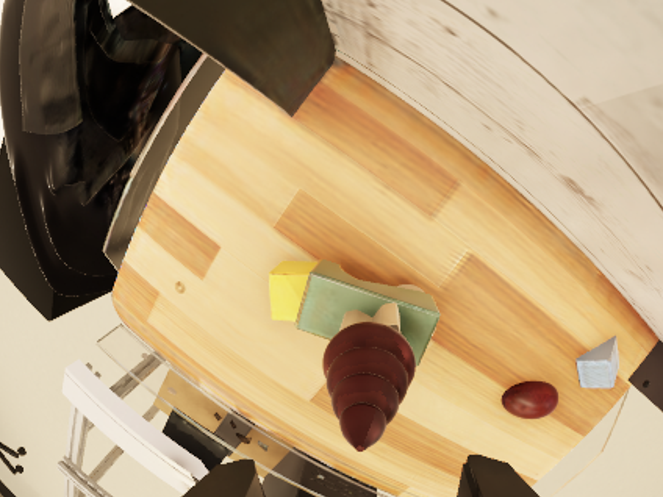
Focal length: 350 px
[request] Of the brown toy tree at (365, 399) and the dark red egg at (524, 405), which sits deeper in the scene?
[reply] Probably the dark red egg.
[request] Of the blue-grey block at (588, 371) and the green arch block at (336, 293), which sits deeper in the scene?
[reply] Probably the blue-grey block.
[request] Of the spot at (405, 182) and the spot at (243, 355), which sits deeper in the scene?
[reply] Probably the spot at (243, 355).
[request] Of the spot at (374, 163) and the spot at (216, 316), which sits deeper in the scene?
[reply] Probably the spot at (216, 316).
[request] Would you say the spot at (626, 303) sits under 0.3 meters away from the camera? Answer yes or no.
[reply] yes
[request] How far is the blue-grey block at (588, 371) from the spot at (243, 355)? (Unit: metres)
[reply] Around 0.251 meters, point to point.
